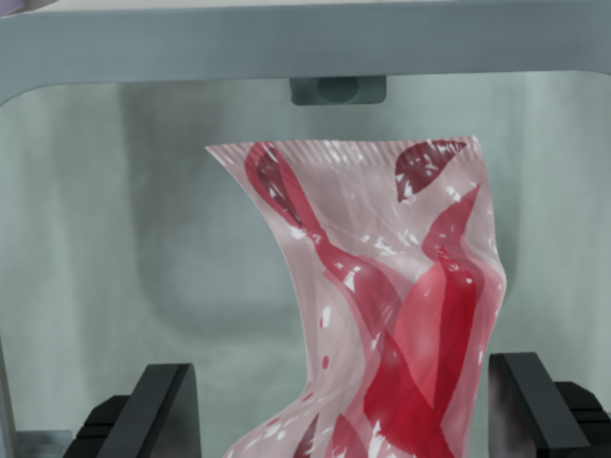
**Question:** How far does the wrapped packet seen at x=389, y=324 lie from the point of view of this shot? In centimeters, please. Round it.
**Answer:** 15

**Question:** From the camera, how far is the spot at x=221, y=414? In centimeters, please. Round it.
**Answer:** 30

**Question:** Could you check if the spot at x=576, y=51 is closer to the camera than 6 cm?
**Answer:** No

**Question:** Judge whether the spot at x=17, y=228 lies more than 30 cm away from the camera.
**Answer:** No

